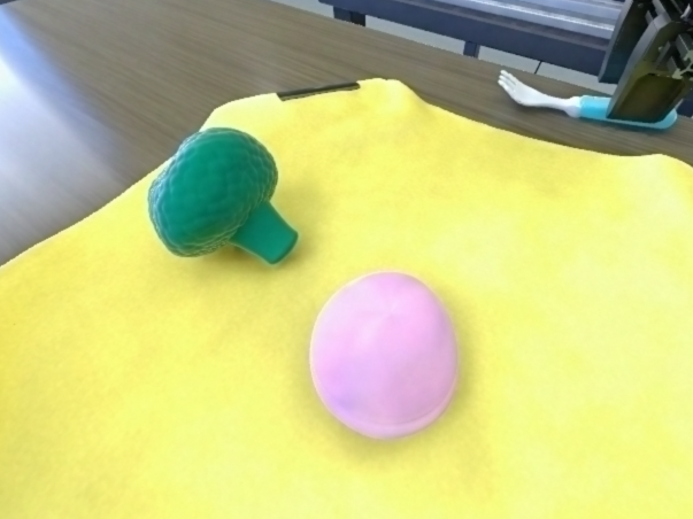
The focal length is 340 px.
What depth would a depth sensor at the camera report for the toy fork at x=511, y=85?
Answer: 194 millimetres
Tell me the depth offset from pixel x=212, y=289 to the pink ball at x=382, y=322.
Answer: -59 millimetres
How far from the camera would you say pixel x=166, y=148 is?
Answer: 197 millimetres
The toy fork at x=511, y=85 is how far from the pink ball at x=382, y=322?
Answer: 191 millimetres
